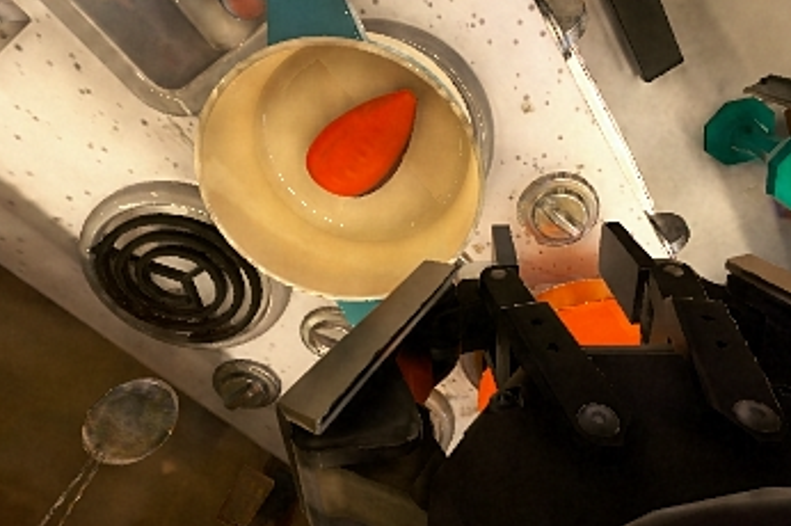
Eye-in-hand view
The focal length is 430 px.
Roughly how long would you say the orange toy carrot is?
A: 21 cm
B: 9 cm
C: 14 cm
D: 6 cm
D: 6 cm
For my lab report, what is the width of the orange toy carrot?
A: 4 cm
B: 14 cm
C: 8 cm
A: 4 cm
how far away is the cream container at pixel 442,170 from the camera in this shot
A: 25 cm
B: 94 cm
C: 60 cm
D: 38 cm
A: 25 cm
